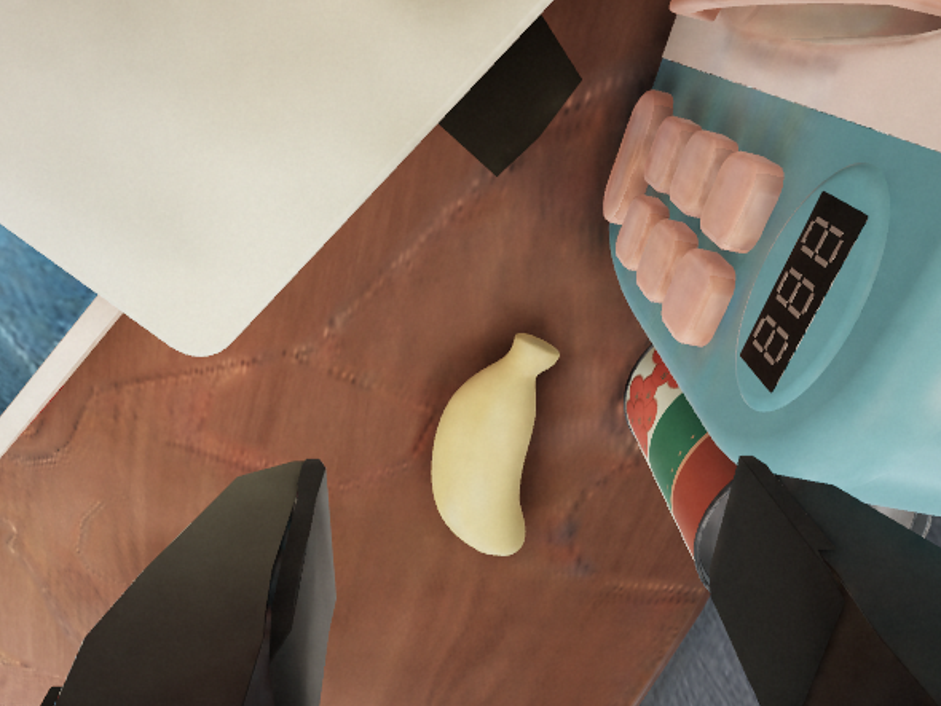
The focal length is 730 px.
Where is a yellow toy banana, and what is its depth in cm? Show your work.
Location: (485, 509)
Endpoints: (437, 430), (527, 447)
Size in pixels = √((527 − 437)² + (447 − 430)²) = 92 px
True size ≈ 3.3 cm
Depth = focal length × true size ÷ size in pixels = 730 × 3.3 ÷ 92 = 26.2 cm
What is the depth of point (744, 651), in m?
0.09
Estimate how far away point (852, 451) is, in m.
0.11
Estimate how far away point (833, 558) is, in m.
0.07
